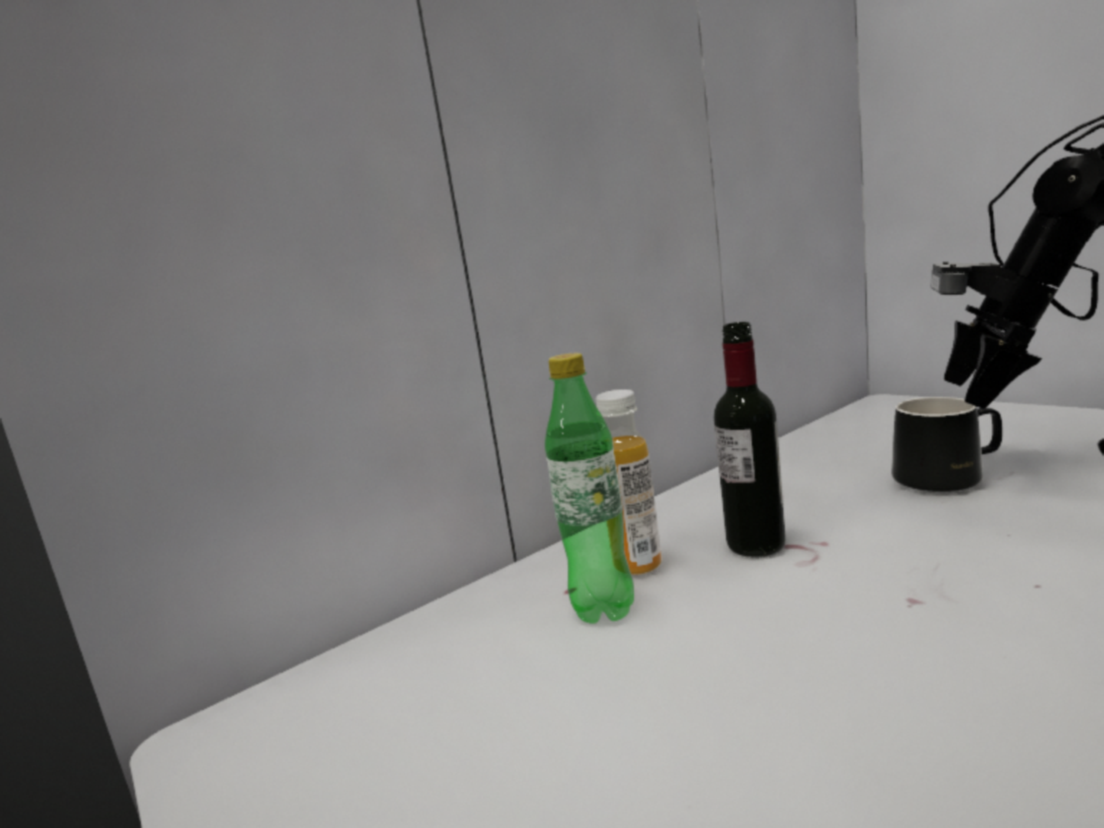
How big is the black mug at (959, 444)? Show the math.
Actual size ~ 12.3 cm
Opposite edges: (893, 444), (1000, 444)
Apparent size = 1000 - 893 = 107 px
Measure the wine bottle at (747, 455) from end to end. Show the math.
Actual size ~ 24.0 cm
Opposite edges: (737, 322), (756, 557)
Apparent size = sqrt((756 - 737)**2 + (557 - 322)**2) = 236 px
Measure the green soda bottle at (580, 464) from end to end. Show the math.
Actual size ~ 21.6 cm
Opposite edges: (567, 378), (605, 615)
Apparent size = sqrt((605 - 567)**2 + (615 - 378)**2) = 240 px
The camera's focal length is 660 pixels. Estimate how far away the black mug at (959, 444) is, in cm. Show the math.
Distance from the camera = focal length * actual size / apparent size = 660 * 12.3 / 107 = 75.9 cm
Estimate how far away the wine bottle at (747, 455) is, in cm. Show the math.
Distance from the camera = focal length * actual size / apparent size = 660 * 24.0 / 236 = 67.1 cm
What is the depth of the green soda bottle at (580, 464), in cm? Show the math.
Distance from the camera = focal length * actual size / apparent size = 660 * 21.6 / 240 = 59.4 cm
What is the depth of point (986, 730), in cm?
41.9
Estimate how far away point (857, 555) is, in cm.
65.6
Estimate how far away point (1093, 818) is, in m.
0.352
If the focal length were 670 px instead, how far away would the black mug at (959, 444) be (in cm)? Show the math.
Distance from the camera = focal length * actual size / apparent size = 670 * 12.3 / 107 = 77.0 cm
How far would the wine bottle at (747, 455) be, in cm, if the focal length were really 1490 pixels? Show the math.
Distance from the camera = focal length * actual size / apparent size = 1490 * 24.0 / 236 = 151.5 cm
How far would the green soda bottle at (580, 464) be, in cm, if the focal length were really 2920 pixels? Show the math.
Distance from the camera = focal length * actual size / apparent size = 2920 * 21.6 / 240 = 262.8 cm
